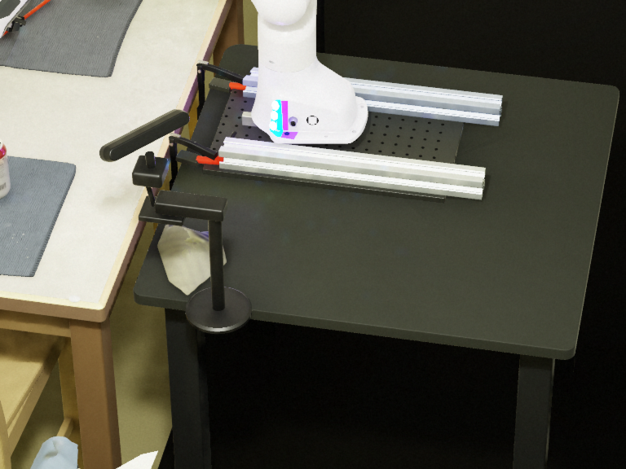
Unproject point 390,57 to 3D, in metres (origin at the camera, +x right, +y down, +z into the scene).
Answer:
(0.194, -0.448, 6.160)

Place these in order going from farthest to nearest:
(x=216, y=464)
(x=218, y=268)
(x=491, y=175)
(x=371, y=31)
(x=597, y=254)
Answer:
(x=371, y=31) → (x=597, y=254) → (x=216, y=464) → (x=491, y=175) → (x=218, y=268)

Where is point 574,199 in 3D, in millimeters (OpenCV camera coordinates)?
(495, -66, 4619)

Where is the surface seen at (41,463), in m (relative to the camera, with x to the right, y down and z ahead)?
(-0.474, 0.401, 4.263)

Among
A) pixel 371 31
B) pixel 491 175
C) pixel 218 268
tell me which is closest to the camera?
pixel 218 268

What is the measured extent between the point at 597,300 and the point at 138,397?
1052 millimetres

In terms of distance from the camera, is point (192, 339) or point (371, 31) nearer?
point (192, 339)

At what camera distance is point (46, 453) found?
428.8 centimetres

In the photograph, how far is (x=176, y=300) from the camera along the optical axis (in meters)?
4.415

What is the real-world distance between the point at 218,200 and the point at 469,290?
51.5 centimetres

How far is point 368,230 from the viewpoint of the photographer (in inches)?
179.42

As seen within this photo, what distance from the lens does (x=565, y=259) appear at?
4.489m

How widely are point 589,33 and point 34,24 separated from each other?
5.803 feet

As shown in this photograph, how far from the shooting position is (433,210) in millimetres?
4599

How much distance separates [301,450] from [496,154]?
32.05 inches

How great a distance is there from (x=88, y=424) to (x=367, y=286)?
1.982 ft

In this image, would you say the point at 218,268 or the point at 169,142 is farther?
the point at 169,142

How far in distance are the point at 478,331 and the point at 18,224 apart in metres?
0.883

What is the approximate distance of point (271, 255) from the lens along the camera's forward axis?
450.5cm

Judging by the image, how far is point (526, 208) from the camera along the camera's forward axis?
4.600 m

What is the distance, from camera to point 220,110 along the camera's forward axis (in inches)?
190.52

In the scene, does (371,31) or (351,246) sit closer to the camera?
(351,246)

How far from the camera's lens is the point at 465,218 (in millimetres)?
4580
